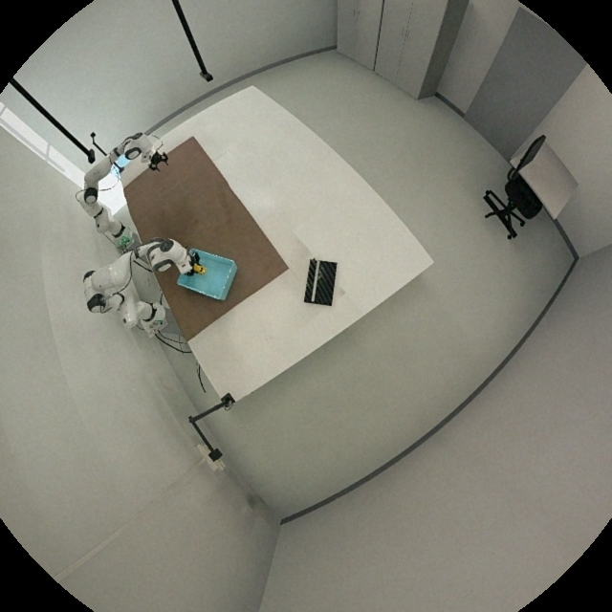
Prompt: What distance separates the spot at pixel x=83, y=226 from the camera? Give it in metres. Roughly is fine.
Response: Depth: 1.8 metres.

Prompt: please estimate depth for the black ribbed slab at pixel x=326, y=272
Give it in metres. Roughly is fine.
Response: Somewhere near 1.5 metres.

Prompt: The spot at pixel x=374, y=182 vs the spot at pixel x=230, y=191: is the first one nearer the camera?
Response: No.

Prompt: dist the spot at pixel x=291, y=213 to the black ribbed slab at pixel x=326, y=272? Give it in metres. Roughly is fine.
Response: Roughly 0.5 metres.

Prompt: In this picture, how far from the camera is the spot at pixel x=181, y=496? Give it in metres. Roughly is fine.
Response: The camera is 1.2 metres from the spot at pixel x=181, y=496.

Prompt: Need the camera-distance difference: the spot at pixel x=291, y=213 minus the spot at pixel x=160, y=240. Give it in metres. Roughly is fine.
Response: Around 0.5 metres deeper.

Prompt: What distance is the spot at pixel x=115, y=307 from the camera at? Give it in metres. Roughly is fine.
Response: Maybe 1.1 metres.

